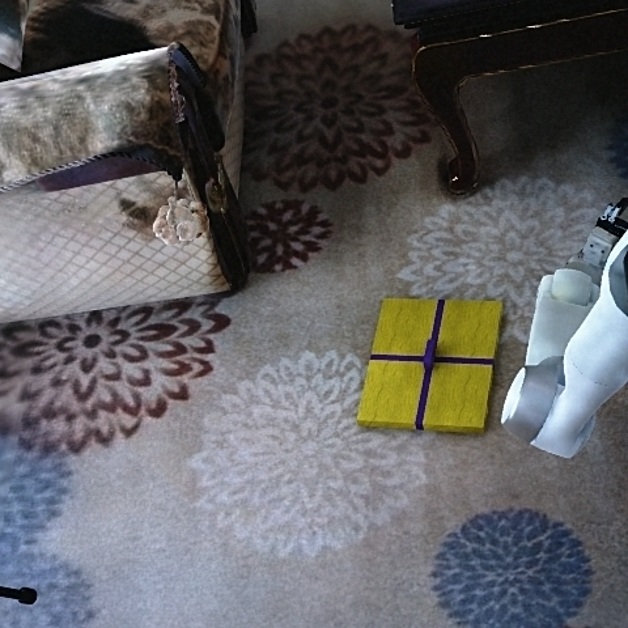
estimated width of the lid: 0.8 feet
